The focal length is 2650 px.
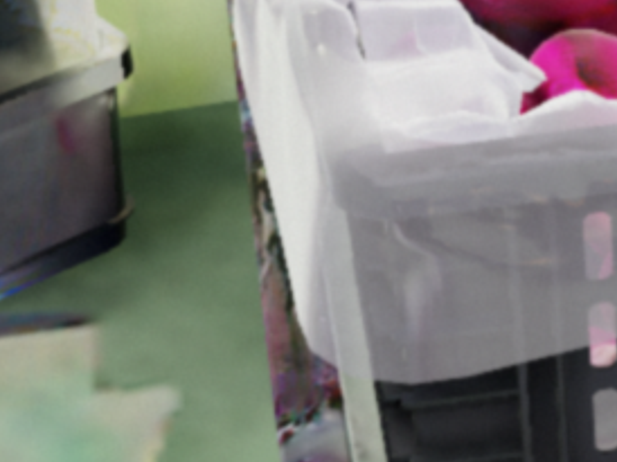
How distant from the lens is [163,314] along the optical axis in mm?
2571

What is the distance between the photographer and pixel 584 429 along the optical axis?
0.837 metres

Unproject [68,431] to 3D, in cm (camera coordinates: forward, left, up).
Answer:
(242.6, 21.7, -18.2)

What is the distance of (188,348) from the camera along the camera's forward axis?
251.6cm

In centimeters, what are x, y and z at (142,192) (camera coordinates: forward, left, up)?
(277.4, 17.2, 4.0)

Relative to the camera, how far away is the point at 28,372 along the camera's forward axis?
2.517 m

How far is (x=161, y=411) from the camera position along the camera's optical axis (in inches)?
95.82

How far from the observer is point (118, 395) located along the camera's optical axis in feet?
8.086

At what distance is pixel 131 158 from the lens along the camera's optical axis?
2.838m

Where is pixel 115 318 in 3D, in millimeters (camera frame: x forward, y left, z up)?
(2576, 186, -85)

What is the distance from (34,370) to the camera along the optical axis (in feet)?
8.262

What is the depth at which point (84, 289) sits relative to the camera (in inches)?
103.48

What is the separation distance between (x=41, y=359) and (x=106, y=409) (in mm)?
116
